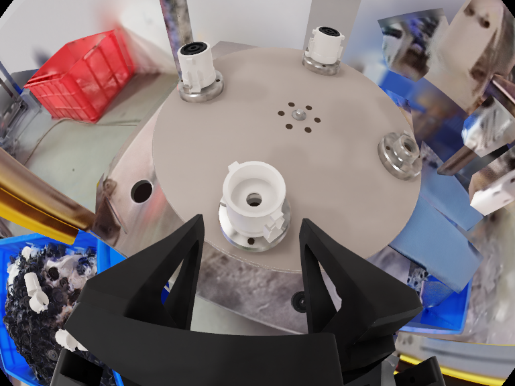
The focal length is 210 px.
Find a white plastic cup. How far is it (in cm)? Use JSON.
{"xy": [264, 174], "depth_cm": 13.1}
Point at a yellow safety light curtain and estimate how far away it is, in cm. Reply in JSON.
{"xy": [41, 216], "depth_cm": 17.3}
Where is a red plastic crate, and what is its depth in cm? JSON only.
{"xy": [74, 94], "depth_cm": 90.5}
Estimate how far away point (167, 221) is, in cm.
29.1
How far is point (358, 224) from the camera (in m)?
0.168
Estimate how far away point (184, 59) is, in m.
0.175
